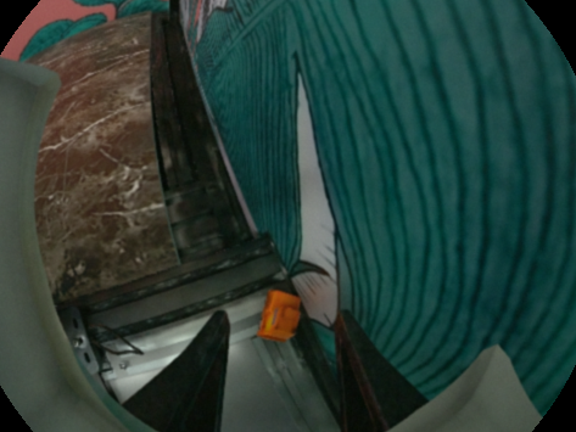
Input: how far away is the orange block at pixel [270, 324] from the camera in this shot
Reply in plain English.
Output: The depth is 7 inches.
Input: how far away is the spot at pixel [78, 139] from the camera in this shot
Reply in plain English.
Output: The depth is 8 inches.
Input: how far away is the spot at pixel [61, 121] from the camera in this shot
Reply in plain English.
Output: The depth is 8 inches.
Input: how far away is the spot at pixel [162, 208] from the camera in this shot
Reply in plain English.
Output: The depth is 8 inches.
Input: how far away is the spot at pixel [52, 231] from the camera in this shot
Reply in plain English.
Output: The depth is 6 inches.
